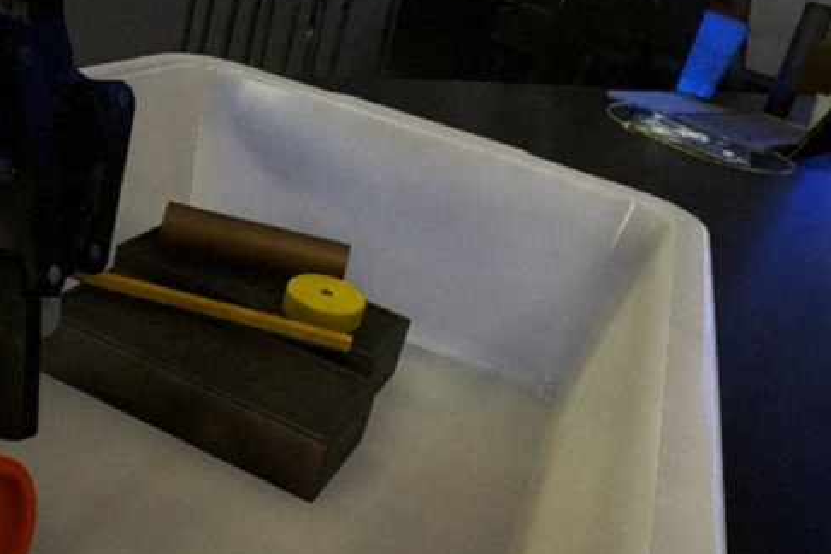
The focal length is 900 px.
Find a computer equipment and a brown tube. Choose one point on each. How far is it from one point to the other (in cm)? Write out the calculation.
Computer equipment: pixel (765, 130), depth ~ 126.3 cm
Brown tube: pixel (286, 248), depth ~ 39.3 cm
Gap across the image ~ 64.8 cm
Depth gap = 126.3 - 39.3 = 87.0 cm
Total distance = sqrt(gap across the image**2 + depth gap**2) = sqrt(64.8**2 + 87.0**2) = 108.5 cm
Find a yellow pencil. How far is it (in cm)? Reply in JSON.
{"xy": [110, 279], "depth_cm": 35.6}
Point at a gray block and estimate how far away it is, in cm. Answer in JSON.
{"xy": [294, 404], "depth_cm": 31.9}
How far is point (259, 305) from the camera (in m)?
0.37
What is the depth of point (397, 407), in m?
0.39
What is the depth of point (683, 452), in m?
0.20
